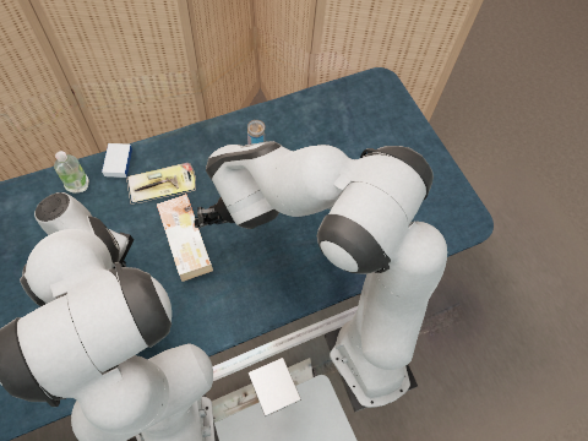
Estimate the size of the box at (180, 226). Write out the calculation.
True size ~ 23.1 cm
Edges: (171, 199), (197, 275)
Size in pixels = sqrt((197 - 171)**2 + (275 - 199)**2) = 80 px
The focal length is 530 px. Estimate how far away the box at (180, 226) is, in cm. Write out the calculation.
Distance = focal length * true size / size in pixels = 530 * 23.1 / 80 = 153.0 cm
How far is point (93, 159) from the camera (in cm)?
157.9
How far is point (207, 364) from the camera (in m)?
0.96
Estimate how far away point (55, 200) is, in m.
1.01
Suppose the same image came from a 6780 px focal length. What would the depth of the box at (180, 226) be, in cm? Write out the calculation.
Distance = focal length * true size / size in pixels = 6780 * 23.1 / 80 = 1957.7 cm
